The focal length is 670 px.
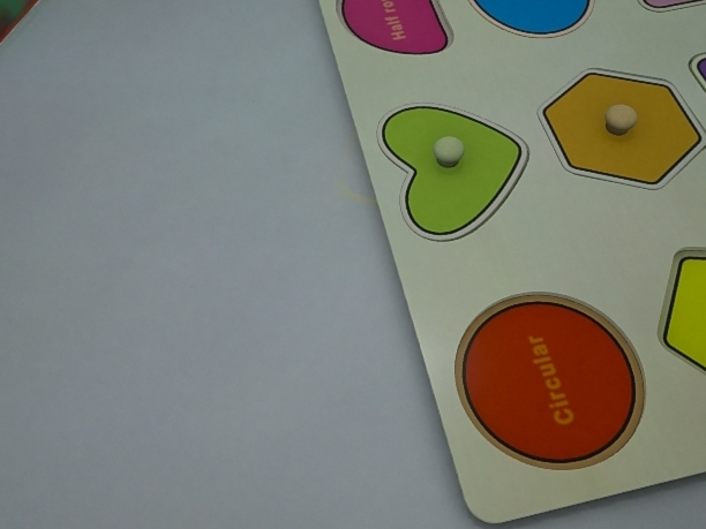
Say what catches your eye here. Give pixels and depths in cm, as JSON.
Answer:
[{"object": "shape puzzle board", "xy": [620, 311], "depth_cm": 25.2}]

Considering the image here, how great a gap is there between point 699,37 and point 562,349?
184 mm

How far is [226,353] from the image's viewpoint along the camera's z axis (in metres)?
0.260

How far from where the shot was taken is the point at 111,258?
285mm

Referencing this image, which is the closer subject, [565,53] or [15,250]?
[15,250]

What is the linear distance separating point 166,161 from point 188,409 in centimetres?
12.1

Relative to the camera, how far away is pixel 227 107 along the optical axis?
326mm

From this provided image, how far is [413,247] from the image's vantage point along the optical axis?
273 millimetres

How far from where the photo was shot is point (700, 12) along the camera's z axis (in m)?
0.332

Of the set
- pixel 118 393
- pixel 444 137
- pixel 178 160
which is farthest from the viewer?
pixel 178 160

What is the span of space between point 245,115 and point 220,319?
0.356ft

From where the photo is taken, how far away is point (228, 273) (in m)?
0.278

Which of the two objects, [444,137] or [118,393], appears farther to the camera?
[444,137]

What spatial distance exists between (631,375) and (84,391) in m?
0.202

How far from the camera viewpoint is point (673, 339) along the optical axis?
9.77 inches

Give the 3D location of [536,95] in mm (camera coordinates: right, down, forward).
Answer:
(85, -79, 311)

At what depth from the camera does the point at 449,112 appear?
0.308m

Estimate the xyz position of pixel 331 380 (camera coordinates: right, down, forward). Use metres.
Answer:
(-0.008, 0.043, 0.251)
